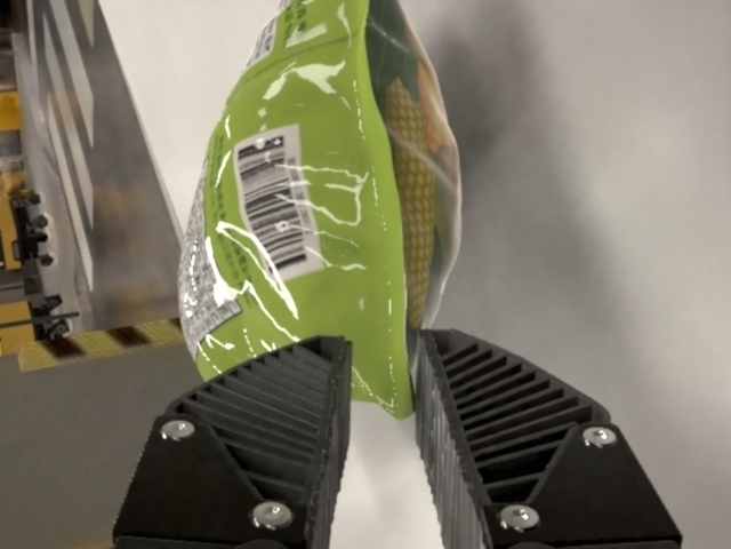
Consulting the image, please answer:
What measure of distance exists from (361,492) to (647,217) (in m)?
0.26

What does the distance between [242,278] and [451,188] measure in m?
0.06

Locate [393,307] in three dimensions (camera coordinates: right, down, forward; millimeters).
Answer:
(6, 7, 181)

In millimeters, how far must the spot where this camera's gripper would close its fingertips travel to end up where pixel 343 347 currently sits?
15

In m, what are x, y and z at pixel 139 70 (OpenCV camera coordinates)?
(-0.208, -0.188, 0.735)

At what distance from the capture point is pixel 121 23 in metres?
0.78

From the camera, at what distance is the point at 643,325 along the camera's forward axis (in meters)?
0.22

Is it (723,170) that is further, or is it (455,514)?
(723,170)

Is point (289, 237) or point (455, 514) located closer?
point (455, 514)

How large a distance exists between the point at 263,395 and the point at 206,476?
1.15 inches

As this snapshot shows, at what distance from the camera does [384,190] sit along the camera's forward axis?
0.19 metres

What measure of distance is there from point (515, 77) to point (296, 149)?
0.09 m

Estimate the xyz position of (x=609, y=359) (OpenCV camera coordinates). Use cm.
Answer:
(7.2, 2.5, 23.4)

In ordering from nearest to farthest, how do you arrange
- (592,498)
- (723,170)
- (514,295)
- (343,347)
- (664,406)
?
(592,498) → (343,347) → (723,170) → (664,406) → (514,295)

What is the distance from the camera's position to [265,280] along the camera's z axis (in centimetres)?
21.1

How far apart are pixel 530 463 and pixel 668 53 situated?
4.80 inches

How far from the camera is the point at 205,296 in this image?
23.2 centimetres

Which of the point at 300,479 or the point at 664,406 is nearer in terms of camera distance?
the point at 300,479

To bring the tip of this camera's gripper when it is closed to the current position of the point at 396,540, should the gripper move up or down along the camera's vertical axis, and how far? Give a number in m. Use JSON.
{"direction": "down", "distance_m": 0.105}

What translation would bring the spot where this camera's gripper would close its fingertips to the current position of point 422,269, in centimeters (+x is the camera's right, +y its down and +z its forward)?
(1.0, -2.6, 3.2)

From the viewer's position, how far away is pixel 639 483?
0.374 ft

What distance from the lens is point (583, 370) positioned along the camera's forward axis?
0.24 m

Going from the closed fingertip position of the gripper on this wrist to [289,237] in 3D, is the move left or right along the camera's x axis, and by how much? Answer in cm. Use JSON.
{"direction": "left", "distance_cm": 2.3}

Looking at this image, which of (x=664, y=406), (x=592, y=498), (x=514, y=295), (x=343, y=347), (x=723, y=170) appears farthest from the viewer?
(x=514, y=295)

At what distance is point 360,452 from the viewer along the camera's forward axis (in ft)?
1.35

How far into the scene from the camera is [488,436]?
5.10 inches

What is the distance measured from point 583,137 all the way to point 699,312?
0.06 m
